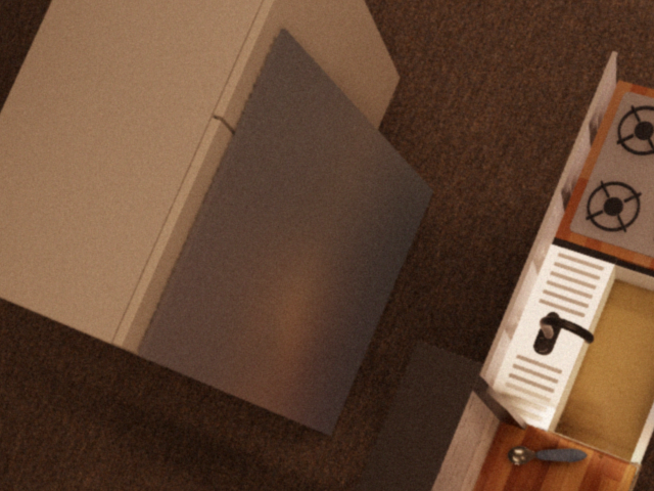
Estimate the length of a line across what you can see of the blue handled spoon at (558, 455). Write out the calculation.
Actual size ≈ 13.5 cm
Opposite edges: (507, 455), (587, 455)
Size in the image = 587 − 507 = 80 px
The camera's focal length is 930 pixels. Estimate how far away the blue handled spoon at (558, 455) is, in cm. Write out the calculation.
Depth = focal length × actual size ÷ size in the image = 930 × 13.5 ÷ 80 = 156.9 cm
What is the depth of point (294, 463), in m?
2.289
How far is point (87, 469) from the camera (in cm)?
242.8
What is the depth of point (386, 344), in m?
2.284
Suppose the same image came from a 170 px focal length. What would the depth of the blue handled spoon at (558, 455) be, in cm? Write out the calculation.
Depth = focal length × actual size ÷ size in the image = 170 × 13.5 ÷ 80 = 28.7 cm
